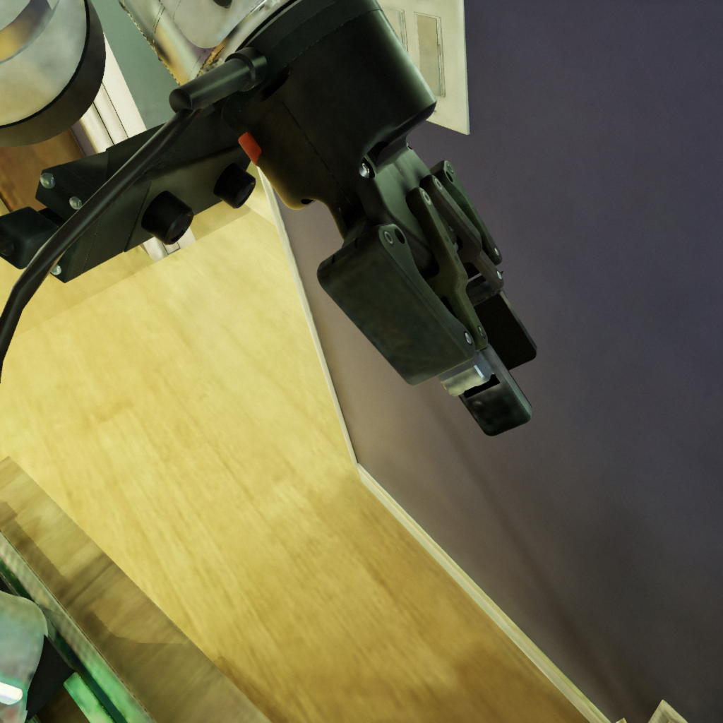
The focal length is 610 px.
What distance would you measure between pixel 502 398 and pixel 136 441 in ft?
6.063

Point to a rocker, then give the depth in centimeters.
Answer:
(429, 47), 52.8 centimeters

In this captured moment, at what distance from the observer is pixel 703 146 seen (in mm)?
385

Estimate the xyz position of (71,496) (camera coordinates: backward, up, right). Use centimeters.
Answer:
(-180.5, -40.2, -86.3)

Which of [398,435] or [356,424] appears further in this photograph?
[356,424]

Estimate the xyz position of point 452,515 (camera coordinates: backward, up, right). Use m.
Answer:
(-1.202, -0.304, 0.181)

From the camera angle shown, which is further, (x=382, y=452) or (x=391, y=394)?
(x=382, y=452)

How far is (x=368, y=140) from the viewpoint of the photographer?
0.709 ft

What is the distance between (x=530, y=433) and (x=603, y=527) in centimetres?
14.3

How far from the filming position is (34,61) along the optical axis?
24.2cm

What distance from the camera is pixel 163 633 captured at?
64.7 centimetres

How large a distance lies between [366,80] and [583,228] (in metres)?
0.346

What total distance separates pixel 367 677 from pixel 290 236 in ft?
3.115

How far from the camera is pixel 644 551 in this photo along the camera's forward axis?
2.308ft

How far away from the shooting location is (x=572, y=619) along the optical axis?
995 millimetres

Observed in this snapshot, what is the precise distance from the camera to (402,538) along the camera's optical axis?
1529 millimetres

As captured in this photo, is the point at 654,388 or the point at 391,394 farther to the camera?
the point at 391,394

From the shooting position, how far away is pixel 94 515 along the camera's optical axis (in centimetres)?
174.2
